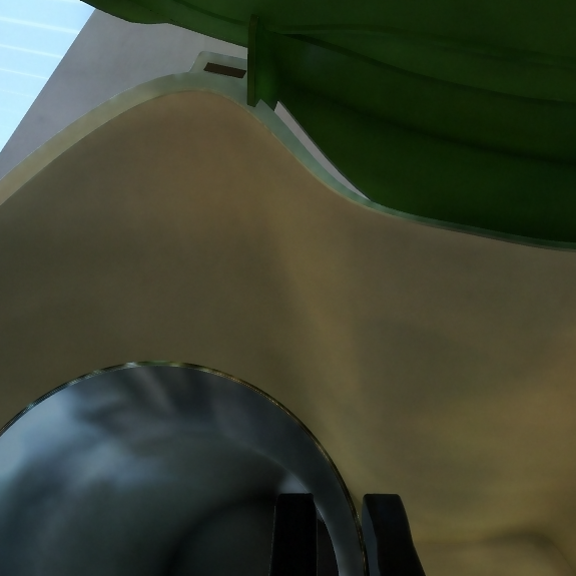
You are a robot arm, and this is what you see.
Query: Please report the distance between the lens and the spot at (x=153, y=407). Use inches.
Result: 6 inches
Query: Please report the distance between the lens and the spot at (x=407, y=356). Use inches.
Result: 8 inches
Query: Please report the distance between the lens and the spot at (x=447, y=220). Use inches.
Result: 6 inches
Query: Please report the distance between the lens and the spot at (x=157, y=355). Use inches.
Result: 10 inches
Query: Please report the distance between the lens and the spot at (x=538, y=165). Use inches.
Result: 6 inches
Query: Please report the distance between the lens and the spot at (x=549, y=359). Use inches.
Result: 7 inches
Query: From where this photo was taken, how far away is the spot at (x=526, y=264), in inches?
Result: 6 inches
